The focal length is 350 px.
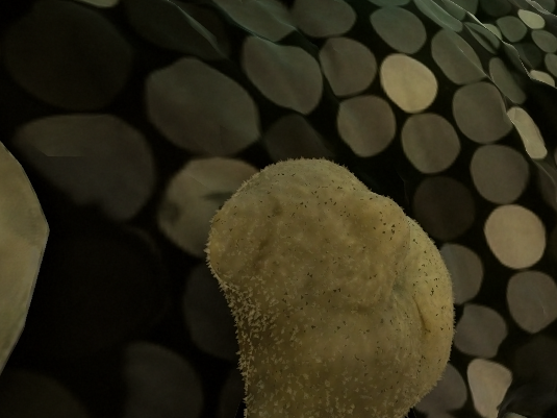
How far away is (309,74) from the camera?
0.211 meters

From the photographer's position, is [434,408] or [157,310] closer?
[157,310]

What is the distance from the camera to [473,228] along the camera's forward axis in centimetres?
21.9

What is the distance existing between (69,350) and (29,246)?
0.047 metres

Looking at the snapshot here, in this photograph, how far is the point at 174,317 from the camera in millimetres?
177

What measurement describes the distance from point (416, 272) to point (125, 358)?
0.131m

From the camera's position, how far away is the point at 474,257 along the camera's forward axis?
0.217m

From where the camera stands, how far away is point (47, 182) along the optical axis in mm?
166

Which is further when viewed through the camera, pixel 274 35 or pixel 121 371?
pixel 274 35

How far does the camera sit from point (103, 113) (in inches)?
6.83

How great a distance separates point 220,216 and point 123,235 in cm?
7.5

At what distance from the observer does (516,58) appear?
25.7 centimetres

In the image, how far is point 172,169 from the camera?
6.75 inches

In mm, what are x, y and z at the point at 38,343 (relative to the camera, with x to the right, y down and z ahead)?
(-95, 54, 157)

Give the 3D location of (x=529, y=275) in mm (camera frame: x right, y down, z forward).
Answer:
(170, 45, 220)

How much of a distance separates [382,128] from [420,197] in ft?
0.163

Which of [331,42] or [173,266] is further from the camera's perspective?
[331,42]
